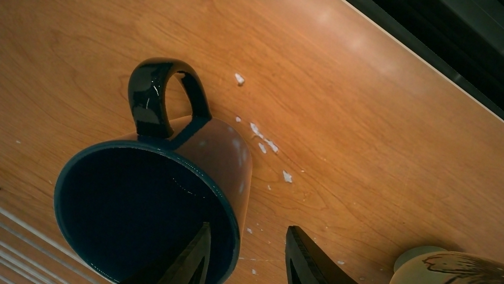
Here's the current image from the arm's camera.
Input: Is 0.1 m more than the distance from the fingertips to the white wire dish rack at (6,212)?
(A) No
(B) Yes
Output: A
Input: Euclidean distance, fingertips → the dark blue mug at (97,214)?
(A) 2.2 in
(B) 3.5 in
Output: B
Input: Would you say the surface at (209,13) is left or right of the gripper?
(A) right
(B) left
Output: B
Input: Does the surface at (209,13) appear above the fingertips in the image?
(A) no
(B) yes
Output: B
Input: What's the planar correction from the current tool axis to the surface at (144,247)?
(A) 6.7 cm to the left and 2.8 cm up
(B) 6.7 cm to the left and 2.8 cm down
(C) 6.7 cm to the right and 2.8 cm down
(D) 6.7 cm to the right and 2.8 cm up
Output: B
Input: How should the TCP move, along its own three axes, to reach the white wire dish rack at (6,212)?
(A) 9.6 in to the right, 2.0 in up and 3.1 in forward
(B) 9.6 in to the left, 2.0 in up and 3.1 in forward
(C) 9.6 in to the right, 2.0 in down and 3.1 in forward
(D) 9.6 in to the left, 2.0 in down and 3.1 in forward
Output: D
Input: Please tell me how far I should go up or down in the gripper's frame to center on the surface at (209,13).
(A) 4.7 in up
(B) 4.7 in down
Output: A
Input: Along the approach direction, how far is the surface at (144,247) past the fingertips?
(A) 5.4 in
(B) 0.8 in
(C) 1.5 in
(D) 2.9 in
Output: B
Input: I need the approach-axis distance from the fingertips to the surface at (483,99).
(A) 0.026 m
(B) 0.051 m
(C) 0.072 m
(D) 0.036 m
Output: C
